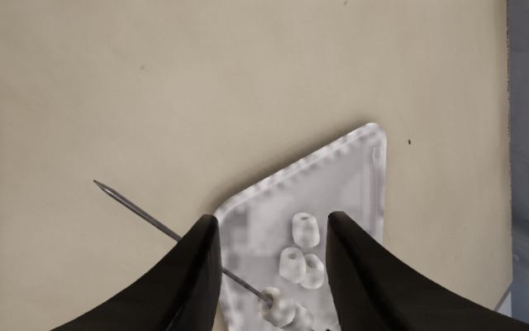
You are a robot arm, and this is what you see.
For a straight-on approach to the metal skewer at x=121, y=201, shift the end effector 5.4 centimeters to the left and 0.6 centimeters up.
To point straight at the white hollow cylinder at x=281, y=305, the robot's hand shifts in its camera picture down.
The spot at x=351, y=26 sits 21.0 centimeters from the gripper's fingertips.
The axial distance from the jaws to the metal skewer at x=121, y=201 is 1.3 centimeters.
